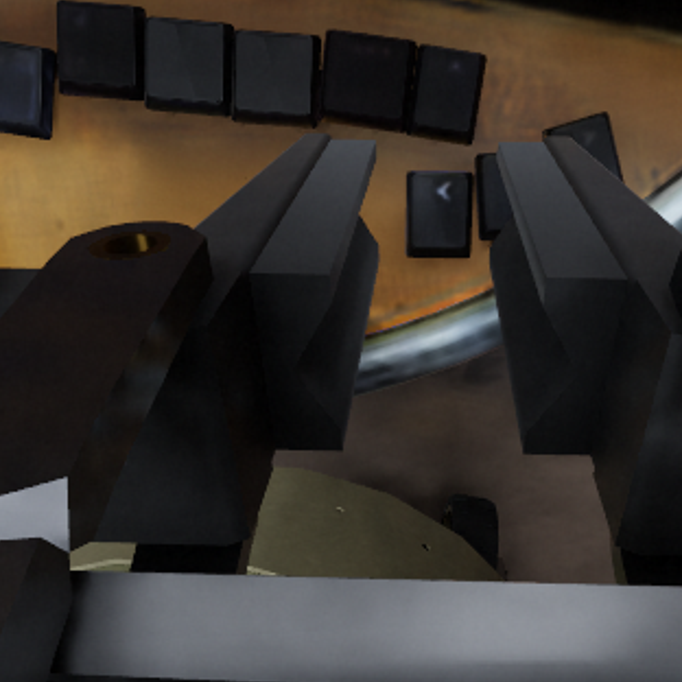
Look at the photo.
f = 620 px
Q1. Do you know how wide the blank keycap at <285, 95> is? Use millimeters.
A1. The blank keycap at <285, 95>: about 17 millimeters.

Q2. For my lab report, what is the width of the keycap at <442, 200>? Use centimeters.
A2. 1.3 centimeters, roughly.

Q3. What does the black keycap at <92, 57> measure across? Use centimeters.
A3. 1.7 centimeters, roughly.

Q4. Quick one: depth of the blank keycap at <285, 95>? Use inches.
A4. Close to 4.9 inches.

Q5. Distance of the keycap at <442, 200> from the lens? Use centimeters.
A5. The camera is 12.7 centimeters from the keycap at <442, 200>.

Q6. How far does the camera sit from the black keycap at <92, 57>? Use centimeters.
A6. It's roughly 12.3 centimeters from the lens.

